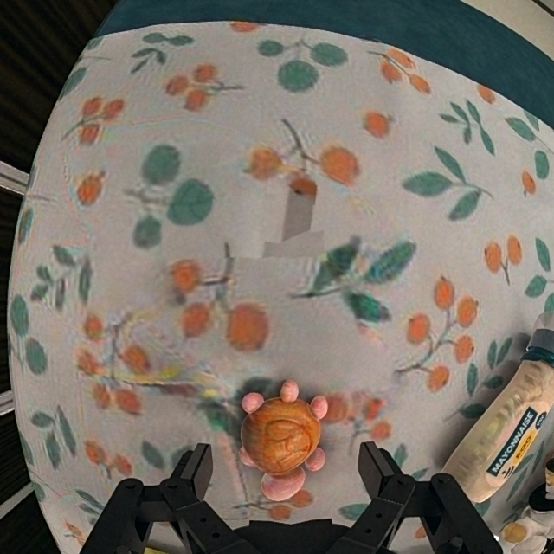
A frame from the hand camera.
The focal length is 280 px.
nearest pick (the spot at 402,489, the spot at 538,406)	the spot at 402,489
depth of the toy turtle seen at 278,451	14.0 cm
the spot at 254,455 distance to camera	14.3 cm
